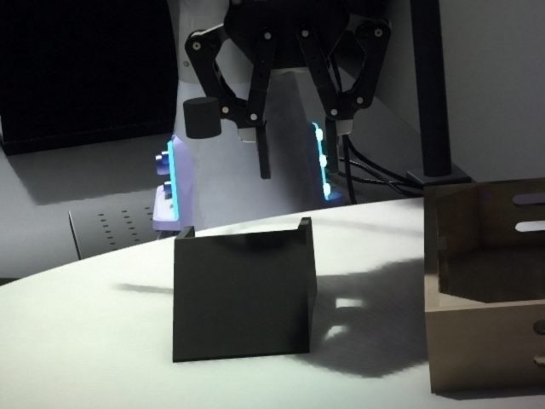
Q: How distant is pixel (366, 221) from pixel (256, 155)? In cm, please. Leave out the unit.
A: 32
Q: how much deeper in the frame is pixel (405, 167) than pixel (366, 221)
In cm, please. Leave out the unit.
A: 76
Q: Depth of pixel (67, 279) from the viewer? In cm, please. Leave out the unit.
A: 155
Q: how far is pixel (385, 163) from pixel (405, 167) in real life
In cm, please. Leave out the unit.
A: 4
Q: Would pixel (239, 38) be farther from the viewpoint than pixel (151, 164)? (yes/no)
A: no
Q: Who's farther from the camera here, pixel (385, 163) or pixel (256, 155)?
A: pixel (385, 163)
